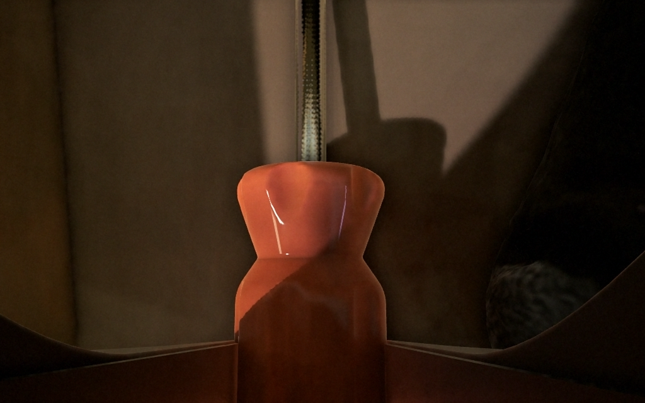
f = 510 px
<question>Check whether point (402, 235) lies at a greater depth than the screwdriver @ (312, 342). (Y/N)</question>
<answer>Y.</answer>
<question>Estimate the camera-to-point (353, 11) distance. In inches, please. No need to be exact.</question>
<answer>5 in.</answer>
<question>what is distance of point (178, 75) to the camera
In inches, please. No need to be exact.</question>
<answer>5 in.</answer>
